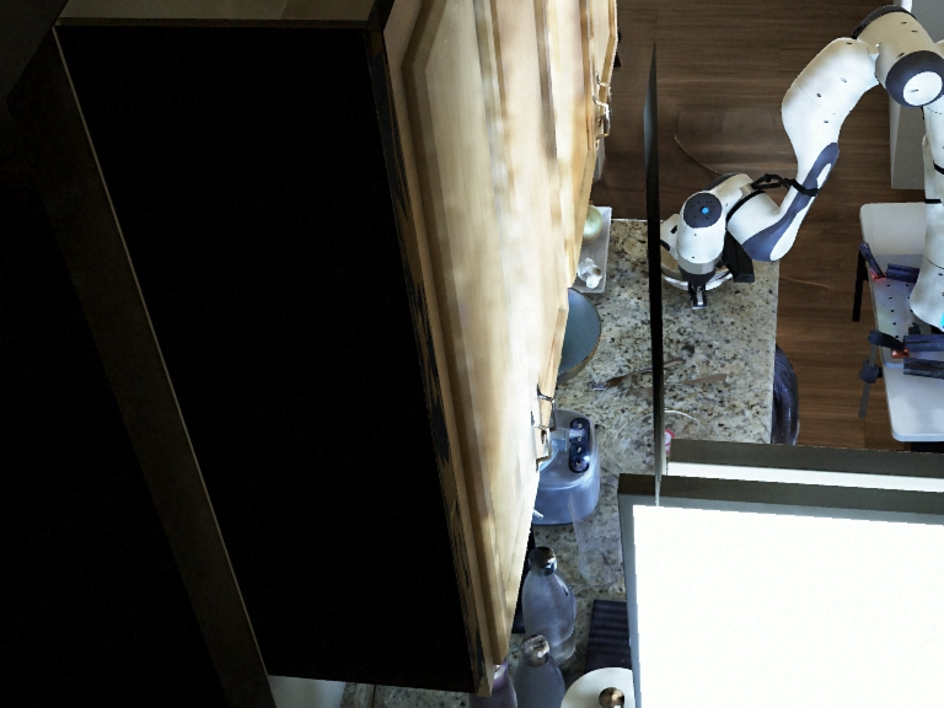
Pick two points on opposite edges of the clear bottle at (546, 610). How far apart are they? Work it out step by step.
Real span ≈ 8.2 cm
Opposite edges: (522, 612), (572, 608)
Span in pixels = √((572 - 522)² + (612 - 608)²) = 50 px
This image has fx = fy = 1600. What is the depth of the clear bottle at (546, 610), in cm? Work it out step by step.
Distance from the camera = focal length · real span / span in pixels = 1600 · 8.2 / 50 = 262.4 cm
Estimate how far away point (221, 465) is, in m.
1.883
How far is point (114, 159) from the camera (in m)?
1.567
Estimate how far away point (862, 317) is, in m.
4.528
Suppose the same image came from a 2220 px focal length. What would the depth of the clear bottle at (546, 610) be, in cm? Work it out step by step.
Distance from the camera = focal length · real span / span in pixels = 2220 · 8.2 / 50 = 364.1 cm
